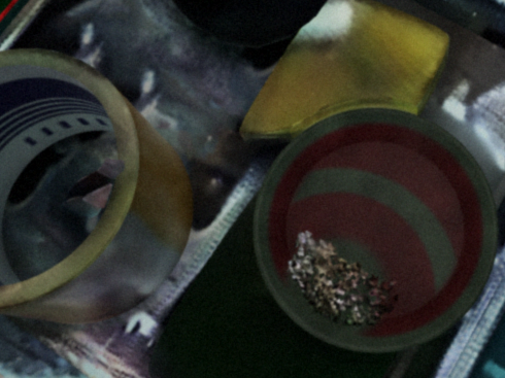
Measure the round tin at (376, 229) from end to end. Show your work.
Real size ≈ 9.7 cm
Opposite edges: (376, 108), (376, 353)
Size in the image = 353 - 108 = 245 px
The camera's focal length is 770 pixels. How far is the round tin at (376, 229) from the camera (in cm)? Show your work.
Distance from the camera = focal length · real size / size in the image = 770 · 9.7 / 245 = 30.5 cm
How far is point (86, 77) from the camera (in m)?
0.26
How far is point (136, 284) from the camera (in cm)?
28.8
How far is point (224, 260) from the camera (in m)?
0.31
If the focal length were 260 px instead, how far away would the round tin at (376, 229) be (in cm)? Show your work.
Distance from the camera = focal length · real size / size in the image = 260 · 9.7 / 245 = 10.3 cm
